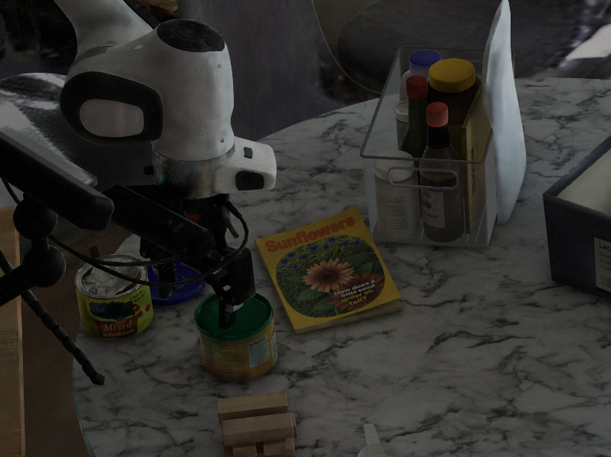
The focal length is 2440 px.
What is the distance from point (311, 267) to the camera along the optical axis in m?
2.867

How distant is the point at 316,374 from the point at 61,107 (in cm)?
43.7

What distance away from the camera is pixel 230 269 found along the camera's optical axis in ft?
8.503

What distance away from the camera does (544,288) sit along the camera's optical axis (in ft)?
9.245

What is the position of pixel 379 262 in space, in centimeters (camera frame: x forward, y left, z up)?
(284.7, -8.7, -4.0)

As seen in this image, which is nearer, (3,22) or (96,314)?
(96,314)

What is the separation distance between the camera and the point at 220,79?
2.500 meters

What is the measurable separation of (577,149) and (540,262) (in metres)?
0.242

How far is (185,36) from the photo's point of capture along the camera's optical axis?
98.11 inches

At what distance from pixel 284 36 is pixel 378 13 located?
0.323 metres

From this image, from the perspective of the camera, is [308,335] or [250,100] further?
[250,100]

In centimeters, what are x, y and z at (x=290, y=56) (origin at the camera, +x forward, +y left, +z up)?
(361.9, 2.3, 25.6)

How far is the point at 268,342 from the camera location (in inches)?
106.83

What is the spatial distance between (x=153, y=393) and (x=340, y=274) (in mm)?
278

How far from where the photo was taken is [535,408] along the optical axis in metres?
2.643

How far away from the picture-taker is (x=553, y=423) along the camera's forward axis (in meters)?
2.620

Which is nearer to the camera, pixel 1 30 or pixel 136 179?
pixel 136 179
